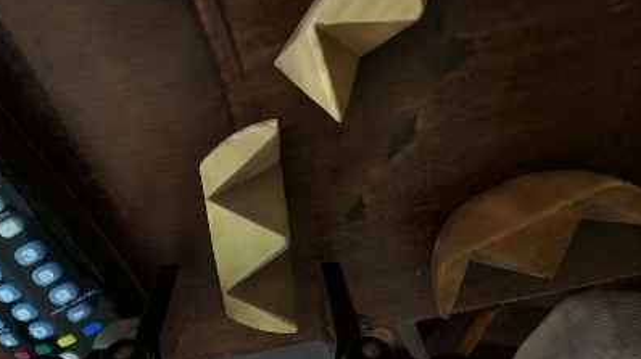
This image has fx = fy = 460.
From fingertips to the spot at (500, 12), what's the distance (cm)? Answer: 11.5
